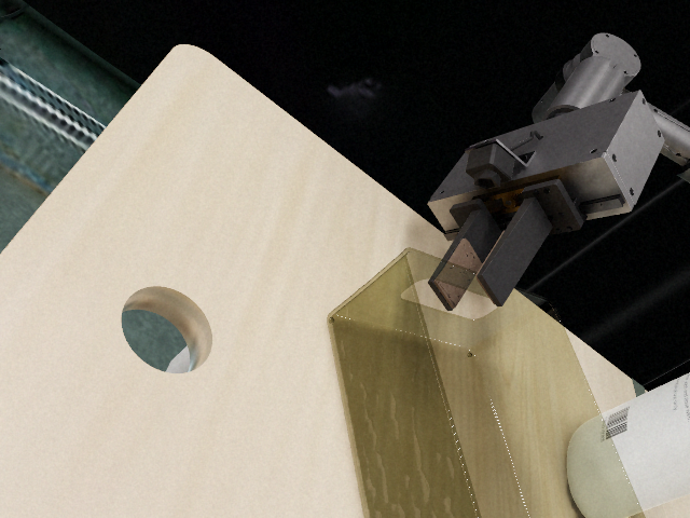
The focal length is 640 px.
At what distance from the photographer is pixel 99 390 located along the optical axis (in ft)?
0.947

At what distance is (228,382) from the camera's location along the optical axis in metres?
0.336

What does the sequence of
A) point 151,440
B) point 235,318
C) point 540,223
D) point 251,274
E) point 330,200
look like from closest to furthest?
point 151,440 < point 235,318 < point 251,274 < point 540,223 < point 330,200

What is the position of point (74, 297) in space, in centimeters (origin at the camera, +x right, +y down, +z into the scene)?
(-12.8, 1.8, 30.6)

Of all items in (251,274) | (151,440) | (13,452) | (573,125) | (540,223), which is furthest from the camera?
(573,125)

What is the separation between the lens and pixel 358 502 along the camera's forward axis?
1.141 feet

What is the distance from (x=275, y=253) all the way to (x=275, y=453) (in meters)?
0.136

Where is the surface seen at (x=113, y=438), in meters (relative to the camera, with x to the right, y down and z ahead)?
(-0.101, 0.078, 0.280)

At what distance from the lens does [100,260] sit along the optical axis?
32.7 cm

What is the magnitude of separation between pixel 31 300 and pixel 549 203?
1.020 feet

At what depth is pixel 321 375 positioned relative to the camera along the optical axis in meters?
0.383

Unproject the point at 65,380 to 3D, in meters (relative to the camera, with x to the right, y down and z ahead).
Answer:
(-0.122, 0.053, 0.281)

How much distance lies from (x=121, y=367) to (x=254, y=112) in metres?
0.254

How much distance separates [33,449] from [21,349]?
0.146 ft

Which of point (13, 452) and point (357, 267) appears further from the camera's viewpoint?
point (357, 267)

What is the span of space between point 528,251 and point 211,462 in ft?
0.775

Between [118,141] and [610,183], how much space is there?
30.3 cm

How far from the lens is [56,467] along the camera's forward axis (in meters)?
0.259

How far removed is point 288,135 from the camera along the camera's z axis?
50.6 cm

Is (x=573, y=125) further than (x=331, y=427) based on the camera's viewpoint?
Yes

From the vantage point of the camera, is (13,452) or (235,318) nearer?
(13,452)

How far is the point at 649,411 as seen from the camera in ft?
1.525

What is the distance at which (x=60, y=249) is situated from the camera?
0.316 metres
